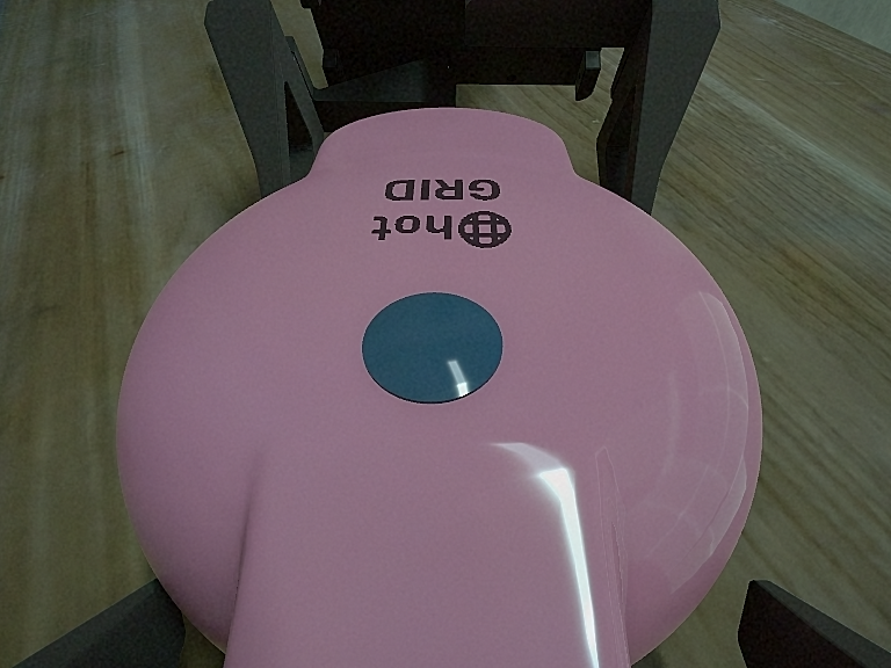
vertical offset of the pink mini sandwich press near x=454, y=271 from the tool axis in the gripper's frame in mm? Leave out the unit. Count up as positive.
55

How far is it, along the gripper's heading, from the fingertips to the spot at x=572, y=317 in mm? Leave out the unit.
10

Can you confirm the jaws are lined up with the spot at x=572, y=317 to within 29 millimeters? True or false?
false

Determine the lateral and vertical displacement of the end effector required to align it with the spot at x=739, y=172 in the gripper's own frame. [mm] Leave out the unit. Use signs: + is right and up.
(121, 56)

